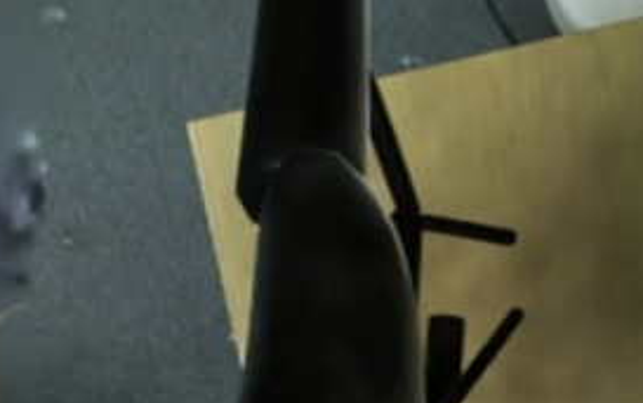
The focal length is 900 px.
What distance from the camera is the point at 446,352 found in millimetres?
201

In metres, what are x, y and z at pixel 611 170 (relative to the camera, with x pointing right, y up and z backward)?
(0.101, 0.010, -0.312)

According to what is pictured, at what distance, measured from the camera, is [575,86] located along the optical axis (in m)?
0.318

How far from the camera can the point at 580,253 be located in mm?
308

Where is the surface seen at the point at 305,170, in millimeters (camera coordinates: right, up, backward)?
(-2, 3, -91)

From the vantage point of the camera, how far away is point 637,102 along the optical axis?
316 mm

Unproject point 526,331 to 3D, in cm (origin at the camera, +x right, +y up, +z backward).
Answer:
(7.1, -4.5, -30.4)

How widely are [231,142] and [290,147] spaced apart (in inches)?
8.96

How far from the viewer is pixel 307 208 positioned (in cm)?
8.8

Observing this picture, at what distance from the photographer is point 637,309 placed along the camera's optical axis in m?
0.304

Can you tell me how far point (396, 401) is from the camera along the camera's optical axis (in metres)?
0.078

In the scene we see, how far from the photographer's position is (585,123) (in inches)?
12.42

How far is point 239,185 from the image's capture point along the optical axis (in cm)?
9.9
